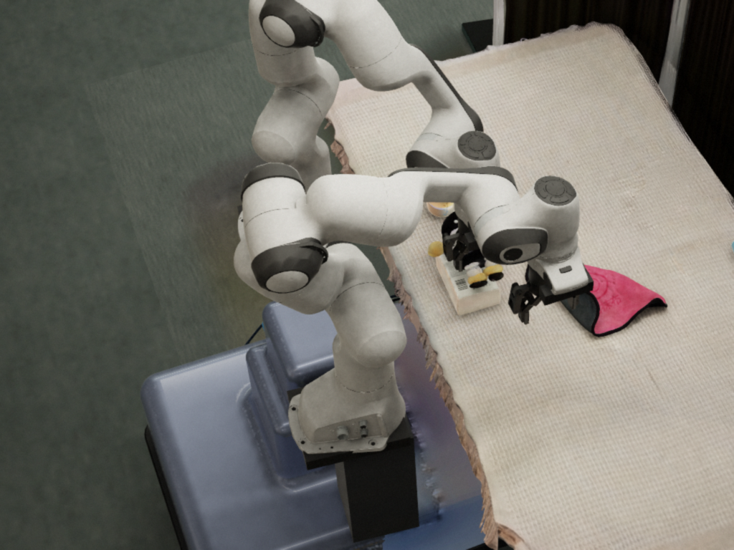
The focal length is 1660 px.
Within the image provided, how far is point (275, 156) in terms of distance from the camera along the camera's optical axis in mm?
3163

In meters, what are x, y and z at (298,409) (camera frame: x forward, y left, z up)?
(3.185, 0.131, -0.258)

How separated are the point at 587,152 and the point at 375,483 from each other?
891 millimetres

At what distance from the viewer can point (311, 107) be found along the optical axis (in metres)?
3.194

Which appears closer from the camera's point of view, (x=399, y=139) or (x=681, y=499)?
(x=681, y=499)

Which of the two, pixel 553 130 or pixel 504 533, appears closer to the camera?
pixel 504 533

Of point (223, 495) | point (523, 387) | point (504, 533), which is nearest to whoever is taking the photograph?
point (504, 533)

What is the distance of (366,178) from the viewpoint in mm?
2623

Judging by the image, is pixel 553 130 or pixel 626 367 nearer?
pixel 626 367

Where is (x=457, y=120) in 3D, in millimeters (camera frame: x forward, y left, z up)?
(3113, -170, 290)

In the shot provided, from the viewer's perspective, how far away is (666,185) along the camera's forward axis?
353.4 cm

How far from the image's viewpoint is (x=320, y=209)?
101.68 inches

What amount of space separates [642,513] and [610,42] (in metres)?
1.252

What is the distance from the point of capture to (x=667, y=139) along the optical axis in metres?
3.618

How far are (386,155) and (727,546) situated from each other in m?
1.164

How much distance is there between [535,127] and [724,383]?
0.774 metres

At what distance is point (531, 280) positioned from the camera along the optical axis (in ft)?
9.510

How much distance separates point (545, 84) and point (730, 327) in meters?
0.774

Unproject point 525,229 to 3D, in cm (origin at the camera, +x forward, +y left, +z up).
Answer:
(273.4, -26.1, 7.5)

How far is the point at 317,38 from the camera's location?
9.598 ft

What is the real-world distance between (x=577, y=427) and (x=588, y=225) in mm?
507

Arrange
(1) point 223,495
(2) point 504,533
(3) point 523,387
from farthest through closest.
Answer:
(1) point 223,495 → (3) point 523,387 → (2) point 504,533

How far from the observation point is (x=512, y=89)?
3.743 meters
